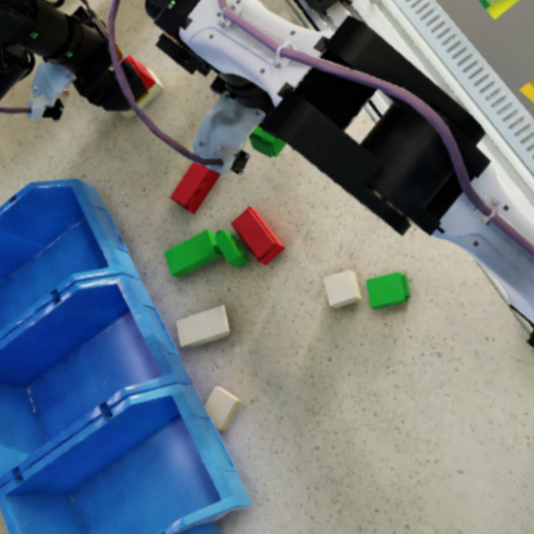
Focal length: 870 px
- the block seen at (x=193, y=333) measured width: 1.4 in.
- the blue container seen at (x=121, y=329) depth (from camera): 43.0 in.
